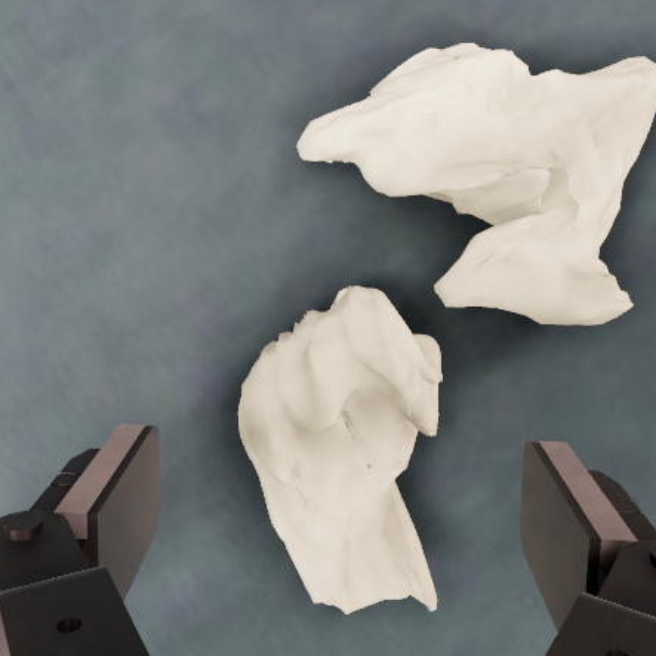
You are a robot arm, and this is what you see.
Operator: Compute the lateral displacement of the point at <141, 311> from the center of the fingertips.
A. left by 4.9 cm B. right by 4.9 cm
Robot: A. left by 4.9 cm
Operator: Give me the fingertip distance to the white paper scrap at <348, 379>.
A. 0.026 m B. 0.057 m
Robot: A. 0.026 m
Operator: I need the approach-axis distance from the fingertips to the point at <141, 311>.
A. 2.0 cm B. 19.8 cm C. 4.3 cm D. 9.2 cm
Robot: C. 4.3 cm
